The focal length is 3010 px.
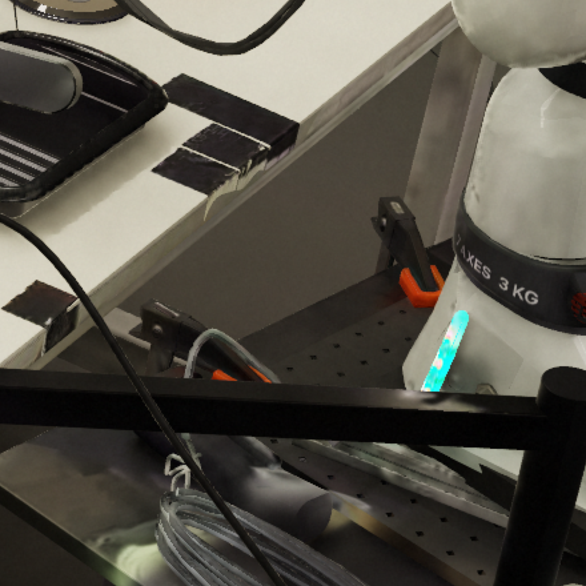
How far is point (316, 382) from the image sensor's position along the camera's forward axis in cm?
208.8

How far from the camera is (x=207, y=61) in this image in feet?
7.857

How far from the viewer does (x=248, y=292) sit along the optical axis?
3.614 m

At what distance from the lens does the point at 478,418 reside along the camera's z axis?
165.9cm

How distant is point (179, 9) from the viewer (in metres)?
2.463

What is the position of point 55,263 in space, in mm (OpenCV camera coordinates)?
(-124, -16, 1566)

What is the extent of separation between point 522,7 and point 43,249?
36.7cm

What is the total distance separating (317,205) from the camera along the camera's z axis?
3.821 m

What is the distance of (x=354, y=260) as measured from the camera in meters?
3.723

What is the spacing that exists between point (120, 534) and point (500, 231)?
310 mm

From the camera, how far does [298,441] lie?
6.608 feet

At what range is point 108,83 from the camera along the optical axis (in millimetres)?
2291

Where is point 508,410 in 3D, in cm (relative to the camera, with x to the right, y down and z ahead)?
(11.8, 6.5, 166.4)

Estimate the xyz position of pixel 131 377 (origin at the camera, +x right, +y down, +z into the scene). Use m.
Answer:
(-0.084, 0.044, 1.570)
